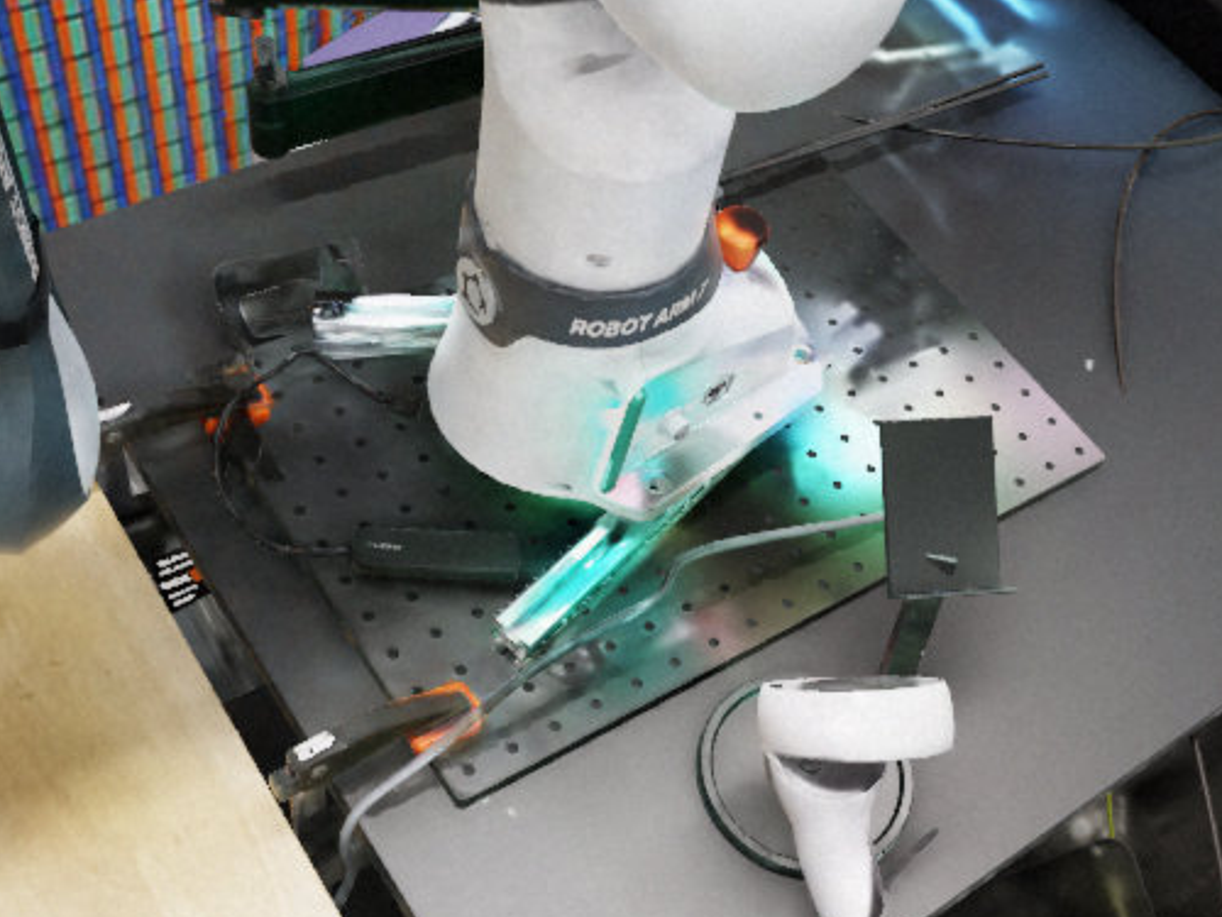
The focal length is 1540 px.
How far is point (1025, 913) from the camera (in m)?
1.531
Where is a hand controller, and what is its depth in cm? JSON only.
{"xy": [819, 795], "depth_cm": 69.2}
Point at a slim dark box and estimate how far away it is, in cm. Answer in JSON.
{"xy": [443, 553], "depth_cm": 81.6}
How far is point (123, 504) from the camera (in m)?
0.875
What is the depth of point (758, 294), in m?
0.807
